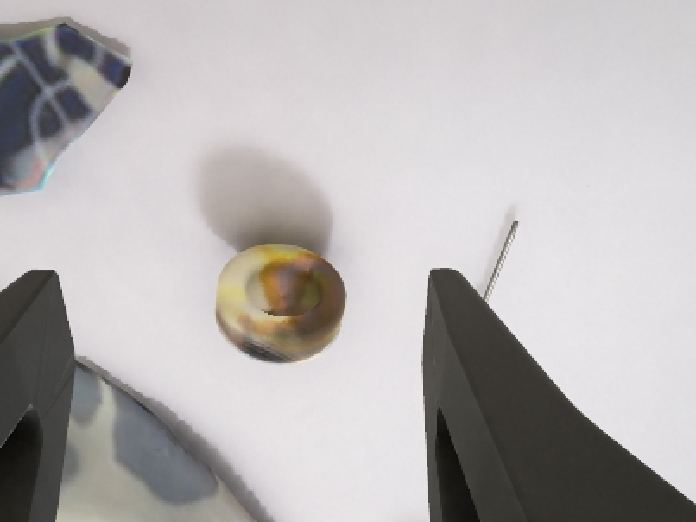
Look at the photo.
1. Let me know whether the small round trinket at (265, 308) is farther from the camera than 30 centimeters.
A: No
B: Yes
A: No
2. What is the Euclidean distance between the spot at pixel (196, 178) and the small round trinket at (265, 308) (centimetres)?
2.0 centimeters
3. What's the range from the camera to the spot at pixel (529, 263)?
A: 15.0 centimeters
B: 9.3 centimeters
A: 15.0 centimeters
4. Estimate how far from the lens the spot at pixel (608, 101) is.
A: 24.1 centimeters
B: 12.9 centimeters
B: 12.9 centimeters
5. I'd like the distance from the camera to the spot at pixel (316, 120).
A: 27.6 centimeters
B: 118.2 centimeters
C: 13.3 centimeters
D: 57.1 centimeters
C: 13.3 centimeters
